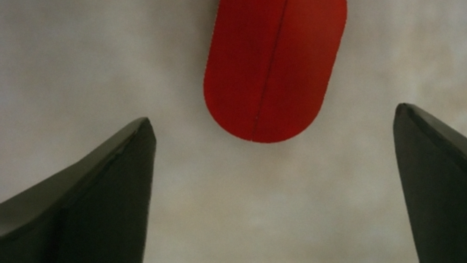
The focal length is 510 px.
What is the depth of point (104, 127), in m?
0.20
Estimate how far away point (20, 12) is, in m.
0.19
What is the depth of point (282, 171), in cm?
21.3
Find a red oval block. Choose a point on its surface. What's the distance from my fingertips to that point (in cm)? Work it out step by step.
Where the fingertips would meet: pixel (273, 106), depth ~ 14.5 cm
Red oval block: pixel (275, 92), depth ~ 16.6 cm
Forward = object depth - fingertip depth = 16.6 - 14.5 = 2.1 cm
Right of the fingertips ~ 0.0 cm
Down from the fingertips ~ -0.4 cm
Total distance = sqrt(forward**2 + right**2 + down**2) = sqrt(2.1**2 + 0.0**2 + (-0.4)**2) = 2.1 cm
